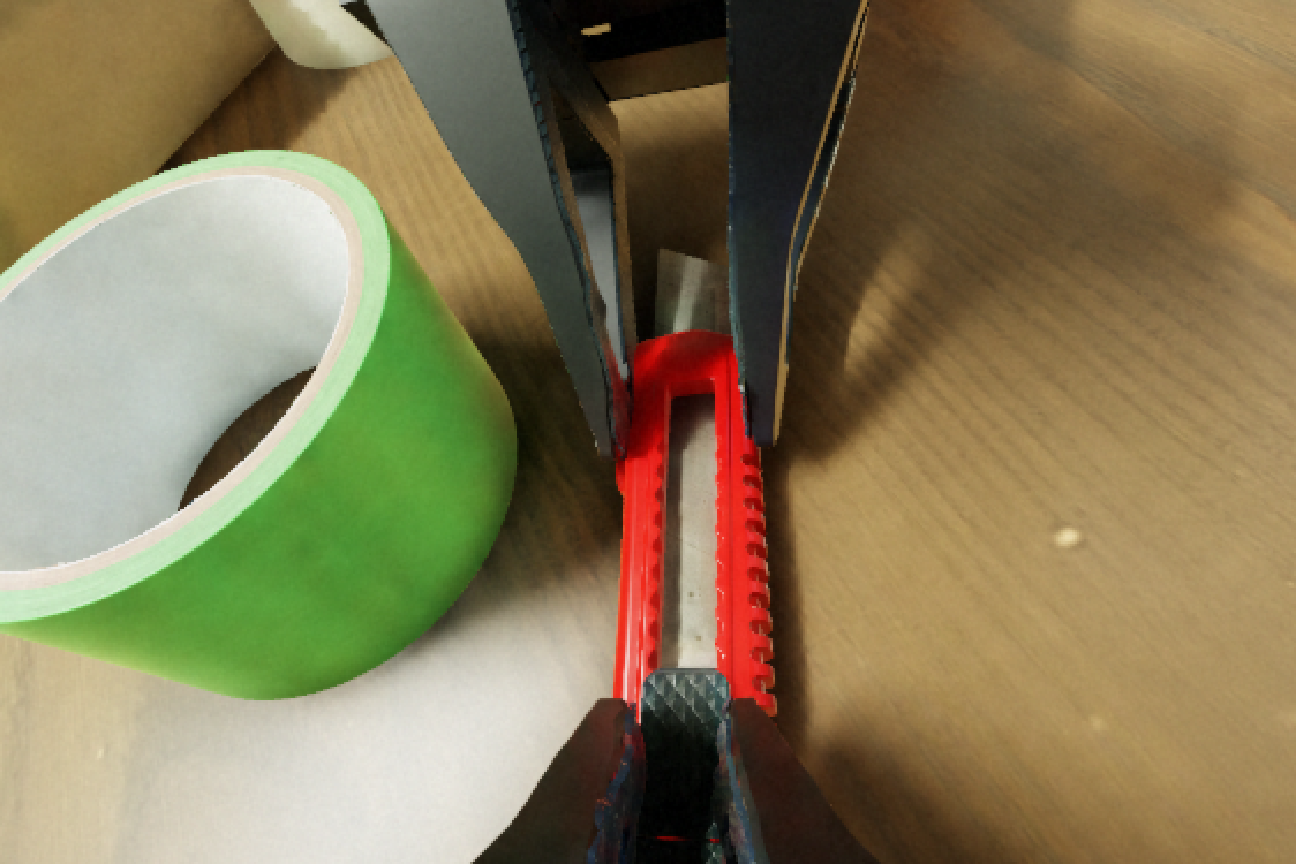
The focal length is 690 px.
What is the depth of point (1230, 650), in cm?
9.9
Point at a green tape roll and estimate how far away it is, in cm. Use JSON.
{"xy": [24, 528], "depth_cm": 12.0}
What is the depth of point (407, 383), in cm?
10.4
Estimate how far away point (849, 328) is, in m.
0.14
